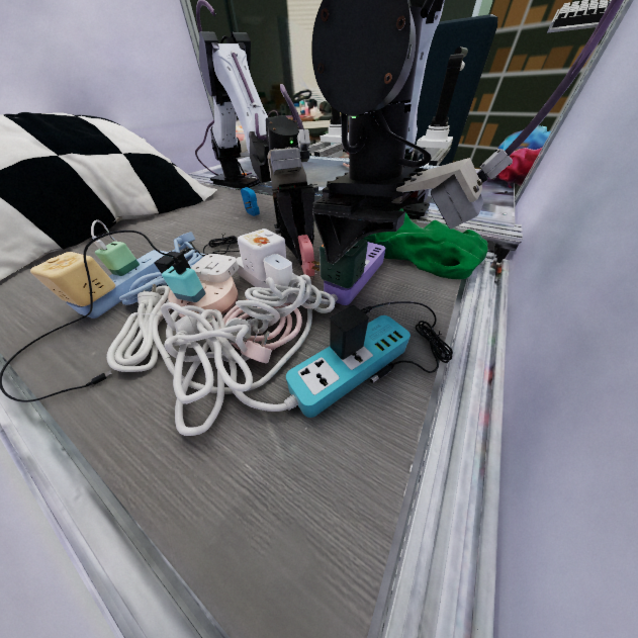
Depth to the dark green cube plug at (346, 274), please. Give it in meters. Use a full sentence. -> Looking through the camera, the dark green cube plug at (346, 274) is about 0.320 meters away.
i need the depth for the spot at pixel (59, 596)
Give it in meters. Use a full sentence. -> The scene depth at the spot at pixel (59, 596) is 0.158 meters.
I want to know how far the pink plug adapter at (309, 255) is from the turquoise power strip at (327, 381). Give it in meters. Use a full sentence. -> Between the pink plug adapter at (309, 255) and the turquoise power strip at (327, 381), the distance is 0.225 meters.
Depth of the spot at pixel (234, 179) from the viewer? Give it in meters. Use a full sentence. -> The spot at pixel (234, 179) is at a depth of 0.818 meters.
